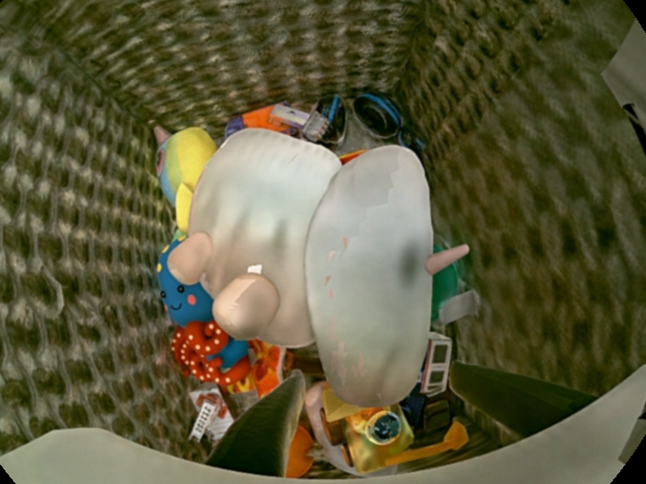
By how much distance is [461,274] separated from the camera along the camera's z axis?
26.9 centimetres

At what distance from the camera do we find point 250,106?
294mm

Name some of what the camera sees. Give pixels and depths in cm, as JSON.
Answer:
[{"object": "yellow-orange toy", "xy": [366, 448], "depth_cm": 18.1}, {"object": "white plush toy", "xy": [364, 268], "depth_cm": 15.7}]

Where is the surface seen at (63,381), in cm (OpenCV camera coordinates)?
(-18.0, 10.1, 10.5)

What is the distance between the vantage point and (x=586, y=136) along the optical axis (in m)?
0.090

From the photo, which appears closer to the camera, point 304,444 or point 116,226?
point 116,226

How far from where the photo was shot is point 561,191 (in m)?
0.121

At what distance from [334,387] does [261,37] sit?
0.292m

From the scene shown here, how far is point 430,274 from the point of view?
0.515 ft

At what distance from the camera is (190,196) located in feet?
0.811

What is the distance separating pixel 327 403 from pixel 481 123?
258 mm

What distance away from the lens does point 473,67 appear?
0.555ft

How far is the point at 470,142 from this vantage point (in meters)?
0.206

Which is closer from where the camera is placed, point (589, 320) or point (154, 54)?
point (589, 320)

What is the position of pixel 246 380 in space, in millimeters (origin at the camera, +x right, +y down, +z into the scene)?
(-84, 156, 264)

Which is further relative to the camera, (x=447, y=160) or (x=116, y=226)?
(x=447, y=160)

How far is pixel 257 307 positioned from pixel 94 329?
0.152 meters

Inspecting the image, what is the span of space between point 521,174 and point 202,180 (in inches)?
10.25
